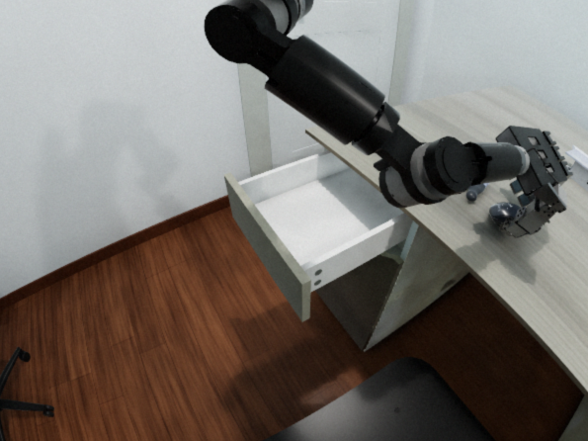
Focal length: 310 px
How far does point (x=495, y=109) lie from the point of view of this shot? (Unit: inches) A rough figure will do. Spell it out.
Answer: Thirty-five inches
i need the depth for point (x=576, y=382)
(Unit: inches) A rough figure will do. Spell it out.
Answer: Eleven inches
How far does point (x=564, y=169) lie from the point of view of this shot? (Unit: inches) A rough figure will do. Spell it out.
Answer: Fourteen inches
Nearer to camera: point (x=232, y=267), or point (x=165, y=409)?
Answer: Point (x=165, y=409)
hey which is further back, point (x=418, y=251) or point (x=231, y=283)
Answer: Point (x=231, y=283)
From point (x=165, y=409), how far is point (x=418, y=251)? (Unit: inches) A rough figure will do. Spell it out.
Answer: Thirty-nine inches
